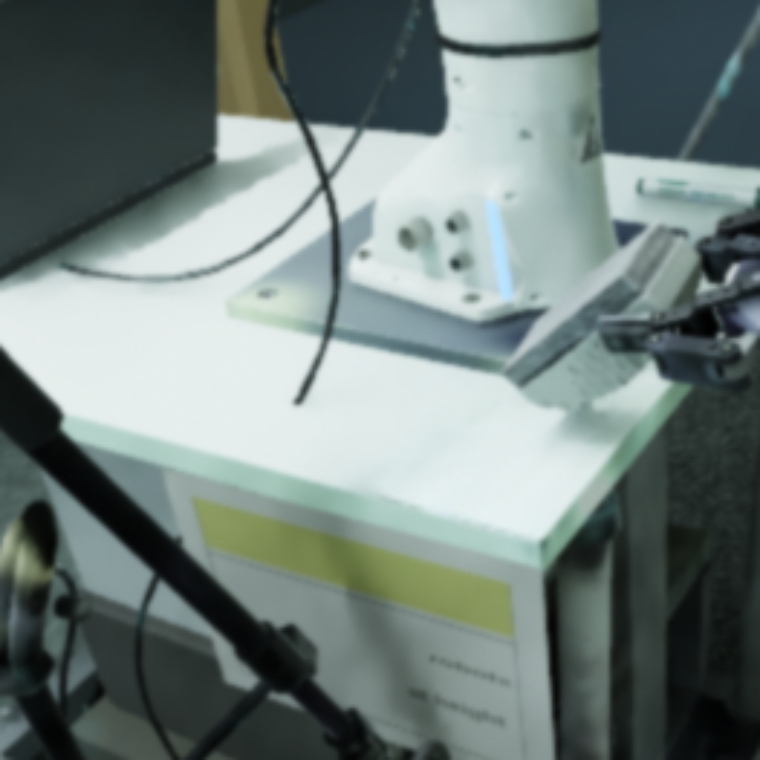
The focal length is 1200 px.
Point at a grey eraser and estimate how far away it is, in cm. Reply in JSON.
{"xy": [640, 284], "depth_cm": 65.9}
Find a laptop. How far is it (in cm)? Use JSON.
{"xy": [82, 148], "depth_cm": 110.8}
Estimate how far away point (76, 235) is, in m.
1.157
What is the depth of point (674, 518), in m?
1.879
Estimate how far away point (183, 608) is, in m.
1.113
